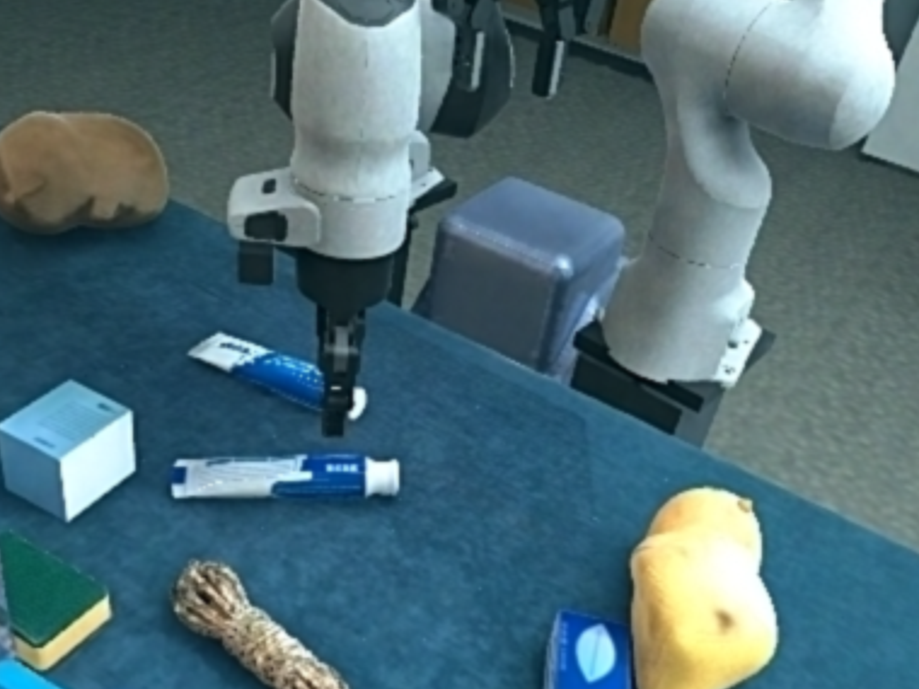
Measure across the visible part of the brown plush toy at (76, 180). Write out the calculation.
True span ≈ 13.3 cm
Opposite edges: (76, 113), (76, 227)
Span in pixels = 227 - 113 = 114 px
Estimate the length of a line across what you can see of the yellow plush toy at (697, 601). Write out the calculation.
True span ≈ 10.3 cm
Opposite edges: (631, 607), (768, 596)
Span in pixels = sqrt((768 - 631)^2 + (607 - 596)^2) = 137 px
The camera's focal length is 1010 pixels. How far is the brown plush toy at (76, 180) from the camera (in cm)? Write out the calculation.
Distance = focal length * true span / span in pixels = 1010 * 13.3 / 114 = 117.8 cm
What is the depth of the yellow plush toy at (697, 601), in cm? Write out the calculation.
Distance = focal length * true span / span in pixels = 1010 * 10.3 / 137 = 75.9 cm
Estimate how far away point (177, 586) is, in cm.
78.0
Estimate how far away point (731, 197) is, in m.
1.006
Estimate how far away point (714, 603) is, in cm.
74.5
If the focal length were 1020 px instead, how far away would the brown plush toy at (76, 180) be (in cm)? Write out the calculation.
Distance = focal length * true span / span in pixels = 1020 * 13.3 / 114 = 119.0 cm
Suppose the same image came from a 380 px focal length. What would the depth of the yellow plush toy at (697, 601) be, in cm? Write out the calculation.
Distance = focal length * true span / span in pixels = 380 * 10.3 / 137 = 28.6 cm
